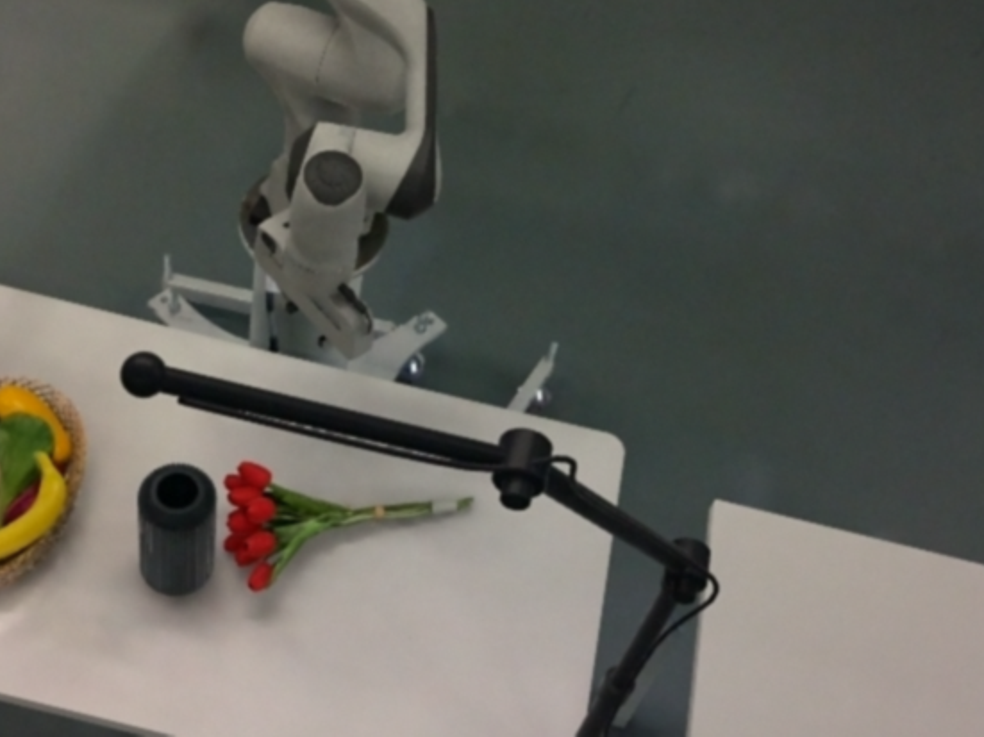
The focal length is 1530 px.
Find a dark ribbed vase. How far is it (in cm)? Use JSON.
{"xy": [183, 529], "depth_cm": 188.5}
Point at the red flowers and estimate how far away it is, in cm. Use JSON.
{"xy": [247, 520], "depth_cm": 200.9}
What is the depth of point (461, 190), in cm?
352.2
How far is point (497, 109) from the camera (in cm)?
369.0
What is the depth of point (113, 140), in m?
3.470
